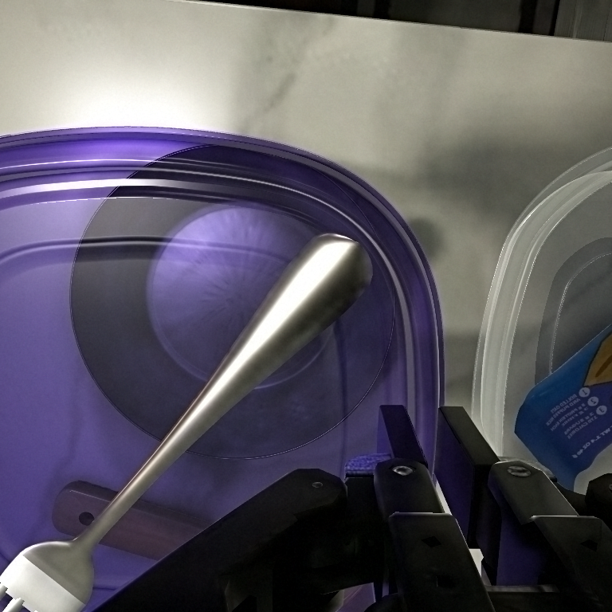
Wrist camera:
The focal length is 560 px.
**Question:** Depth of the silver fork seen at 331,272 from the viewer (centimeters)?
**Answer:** Its depth is about 15.1 centimeters.

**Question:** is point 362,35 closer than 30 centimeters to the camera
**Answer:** yes

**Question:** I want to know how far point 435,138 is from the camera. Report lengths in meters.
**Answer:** Approximately 0.239 meters.

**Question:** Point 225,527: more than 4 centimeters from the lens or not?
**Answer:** yes

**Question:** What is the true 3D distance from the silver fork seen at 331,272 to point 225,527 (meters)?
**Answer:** They're about 0.075 meters apart.

